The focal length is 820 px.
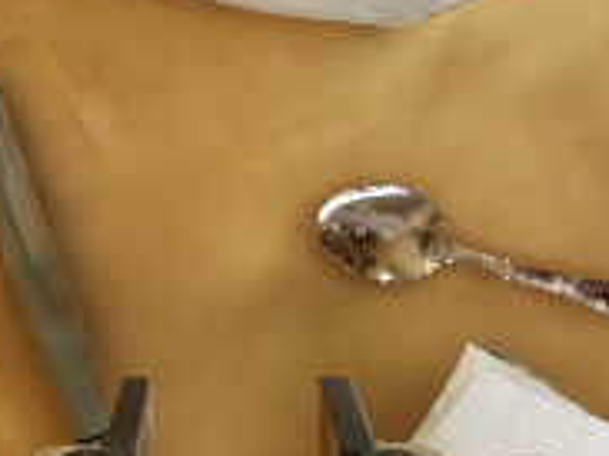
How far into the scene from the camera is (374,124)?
1.178 ft

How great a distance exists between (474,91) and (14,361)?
0.772 feet

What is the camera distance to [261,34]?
1.137 ft

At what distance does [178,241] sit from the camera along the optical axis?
0.359m

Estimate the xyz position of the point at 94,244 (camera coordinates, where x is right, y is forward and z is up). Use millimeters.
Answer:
(-93, 356, -7)

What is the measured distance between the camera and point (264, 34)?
1.137 feet

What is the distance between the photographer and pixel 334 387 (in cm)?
16.9

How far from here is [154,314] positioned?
365mm

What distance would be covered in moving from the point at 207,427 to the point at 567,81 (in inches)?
8.67

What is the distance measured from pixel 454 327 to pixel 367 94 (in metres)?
0.112

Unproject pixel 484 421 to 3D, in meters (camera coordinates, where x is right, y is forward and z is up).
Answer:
(0.065, 0.316, -0.071)

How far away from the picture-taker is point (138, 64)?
0.343m

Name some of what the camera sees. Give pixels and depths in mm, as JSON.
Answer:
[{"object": "silver spoon", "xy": [420, 237], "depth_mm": 368}, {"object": "black spatula", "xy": [38, 254], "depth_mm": 329}]

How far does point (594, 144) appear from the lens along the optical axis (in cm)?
37.1

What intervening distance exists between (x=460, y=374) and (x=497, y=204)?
89 millimetres
